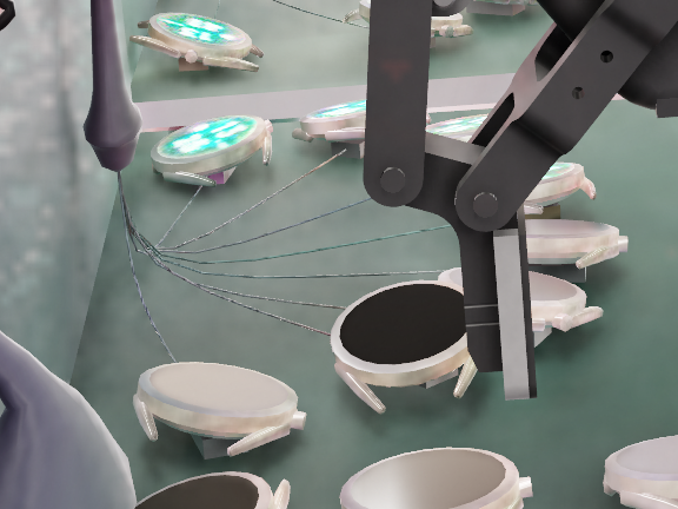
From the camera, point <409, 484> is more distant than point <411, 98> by fourteen centimetres.
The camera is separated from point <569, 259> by seventy-six centimetres.
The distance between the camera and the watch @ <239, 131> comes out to ninety centimetres.
